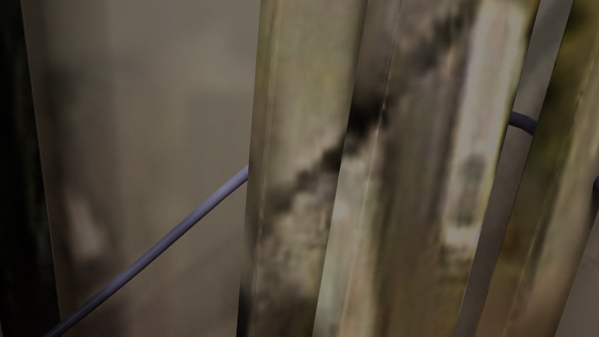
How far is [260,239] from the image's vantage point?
0.170 m

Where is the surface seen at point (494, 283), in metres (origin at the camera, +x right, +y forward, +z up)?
(0.066, 0.169, -0.039)

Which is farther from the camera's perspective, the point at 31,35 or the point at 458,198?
the point at 31,35

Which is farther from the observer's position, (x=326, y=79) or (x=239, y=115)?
(x=239, y=115)

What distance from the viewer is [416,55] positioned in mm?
142

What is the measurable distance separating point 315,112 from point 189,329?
225mm

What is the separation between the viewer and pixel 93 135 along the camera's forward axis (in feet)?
0.875

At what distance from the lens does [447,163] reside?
0.529 feet

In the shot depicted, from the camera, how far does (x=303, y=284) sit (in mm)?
184

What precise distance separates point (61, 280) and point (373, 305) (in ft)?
0.647

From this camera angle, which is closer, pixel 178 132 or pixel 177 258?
pixel 178 132

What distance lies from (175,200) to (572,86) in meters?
0.220

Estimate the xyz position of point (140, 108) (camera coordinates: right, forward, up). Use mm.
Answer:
(-84, 273, 32)

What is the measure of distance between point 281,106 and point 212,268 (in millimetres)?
195

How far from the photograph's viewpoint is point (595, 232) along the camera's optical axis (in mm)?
217

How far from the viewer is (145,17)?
0.848 feet

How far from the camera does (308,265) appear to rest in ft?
0.599

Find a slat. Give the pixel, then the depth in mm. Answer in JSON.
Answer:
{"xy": [559, 179], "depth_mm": 152}
